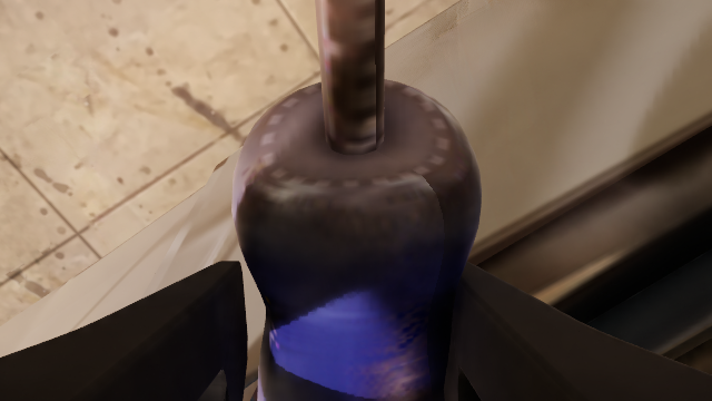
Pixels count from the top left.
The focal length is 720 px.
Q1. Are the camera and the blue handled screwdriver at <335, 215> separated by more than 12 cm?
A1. Nope.

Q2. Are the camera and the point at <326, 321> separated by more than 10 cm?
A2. Nope.

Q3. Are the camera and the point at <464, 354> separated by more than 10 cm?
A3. Nope.

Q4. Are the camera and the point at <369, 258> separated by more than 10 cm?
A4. Nope.

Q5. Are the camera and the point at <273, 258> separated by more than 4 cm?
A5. Yep.

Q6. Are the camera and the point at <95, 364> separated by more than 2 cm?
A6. Yep.

